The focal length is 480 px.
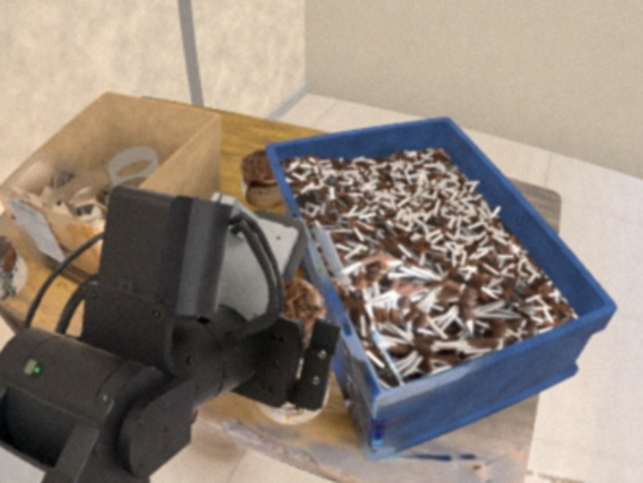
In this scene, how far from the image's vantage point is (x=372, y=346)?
1.601 ft

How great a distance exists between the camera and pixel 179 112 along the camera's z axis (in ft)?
2.326

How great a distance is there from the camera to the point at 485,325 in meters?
0.504

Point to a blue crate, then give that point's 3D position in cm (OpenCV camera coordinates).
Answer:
[530, 366], at (22.4, 13.9, 47.5)

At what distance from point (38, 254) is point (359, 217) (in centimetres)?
50.2

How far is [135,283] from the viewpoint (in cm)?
21.3

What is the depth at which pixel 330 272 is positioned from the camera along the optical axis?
533mm

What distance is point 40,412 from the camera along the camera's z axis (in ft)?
0.518

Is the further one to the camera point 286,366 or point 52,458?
point 286,366

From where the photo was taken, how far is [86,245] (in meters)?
0.357

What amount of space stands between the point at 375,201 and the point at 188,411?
18.84 inches

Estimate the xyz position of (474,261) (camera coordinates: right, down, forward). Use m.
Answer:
(0.189, 0.025, 0.574)

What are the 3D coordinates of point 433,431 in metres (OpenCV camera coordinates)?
(0.120, 0.213, 0.495)

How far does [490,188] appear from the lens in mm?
645

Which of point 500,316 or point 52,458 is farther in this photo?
point 500,316

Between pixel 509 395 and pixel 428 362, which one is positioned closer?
pixel 428 362

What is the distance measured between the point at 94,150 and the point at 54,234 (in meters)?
0.242

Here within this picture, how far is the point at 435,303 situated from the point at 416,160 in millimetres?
281
